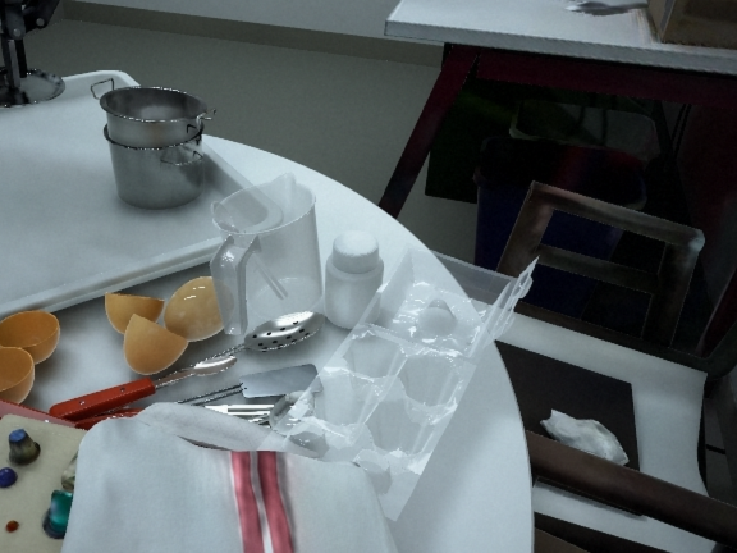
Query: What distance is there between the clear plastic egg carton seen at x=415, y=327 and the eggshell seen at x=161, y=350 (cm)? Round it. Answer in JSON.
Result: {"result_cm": 19}
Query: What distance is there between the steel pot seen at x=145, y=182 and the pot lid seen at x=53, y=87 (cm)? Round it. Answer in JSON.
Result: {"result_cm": 13}
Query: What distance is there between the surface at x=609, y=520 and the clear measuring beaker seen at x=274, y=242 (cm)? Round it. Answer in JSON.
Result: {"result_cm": 59}
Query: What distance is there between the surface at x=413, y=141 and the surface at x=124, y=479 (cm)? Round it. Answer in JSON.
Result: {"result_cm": 112}
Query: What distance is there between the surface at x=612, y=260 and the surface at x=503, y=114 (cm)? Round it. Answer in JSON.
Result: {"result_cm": 51}
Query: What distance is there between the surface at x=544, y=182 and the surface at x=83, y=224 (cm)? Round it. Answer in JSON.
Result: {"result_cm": 129}
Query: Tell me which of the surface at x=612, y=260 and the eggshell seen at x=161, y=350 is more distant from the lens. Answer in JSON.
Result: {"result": "surface at x=612, y=260"}
